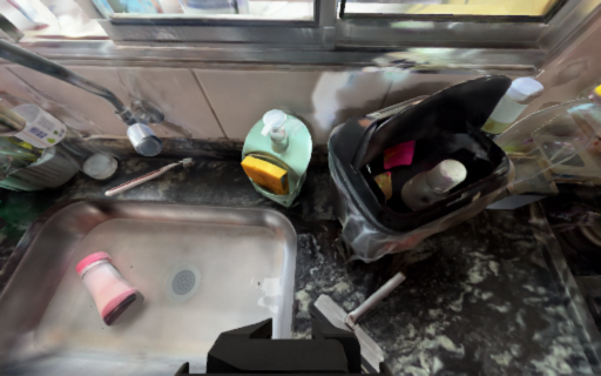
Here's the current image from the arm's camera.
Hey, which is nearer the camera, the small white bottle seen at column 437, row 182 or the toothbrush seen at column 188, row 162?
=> The small white bottle is in front.
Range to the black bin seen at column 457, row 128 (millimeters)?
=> Looks like 271 millimeters.
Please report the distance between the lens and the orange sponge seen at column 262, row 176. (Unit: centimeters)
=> That's 36.3 centimeters.
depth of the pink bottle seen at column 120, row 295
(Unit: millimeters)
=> 444 millimeters from the camera.
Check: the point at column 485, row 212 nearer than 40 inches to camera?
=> yes
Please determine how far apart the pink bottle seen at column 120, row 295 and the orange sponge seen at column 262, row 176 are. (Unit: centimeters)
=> Around 41.4 centimeters, point to point.
